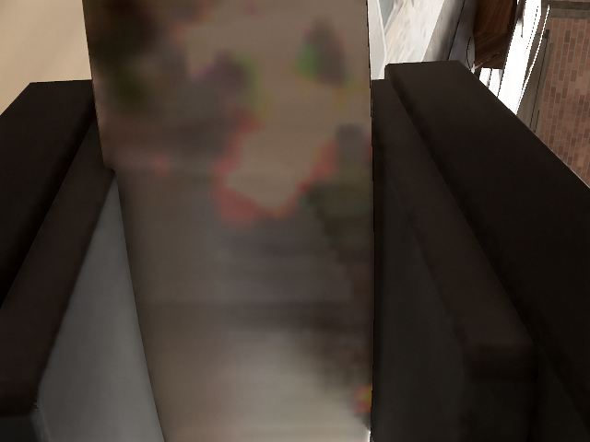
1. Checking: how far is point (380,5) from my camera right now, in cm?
36.4 centimetres.
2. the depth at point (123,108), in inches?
1.8 inches.
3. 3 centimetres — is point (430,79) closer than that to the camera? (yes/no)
No.
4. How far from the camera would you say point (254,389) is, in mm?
55 millimetres.
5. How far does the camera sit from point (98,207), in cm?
4.1 centimetres.
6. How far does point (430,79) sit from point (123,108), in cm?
2.5 centimetres.
